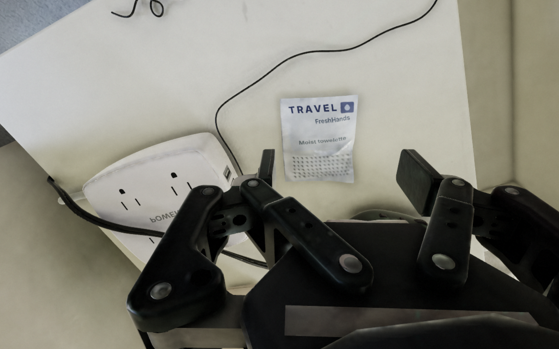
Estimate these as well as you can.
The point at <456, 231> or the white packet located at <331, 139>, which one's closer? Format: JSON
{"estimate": "point at <456, 231>"}

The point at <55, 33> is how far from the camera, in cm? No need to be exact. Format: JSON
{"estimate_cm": 19}

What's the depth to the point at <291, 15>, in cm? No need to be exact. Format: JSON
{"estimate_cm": 18}

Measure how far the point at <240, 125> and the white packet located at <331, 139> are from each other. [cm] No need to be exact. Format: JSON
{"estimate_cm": 8}

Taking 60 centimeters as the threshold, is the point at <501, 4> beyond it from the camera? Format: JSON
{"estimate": false}

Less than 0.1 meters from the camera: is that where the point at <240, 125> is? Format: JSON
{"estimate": false}

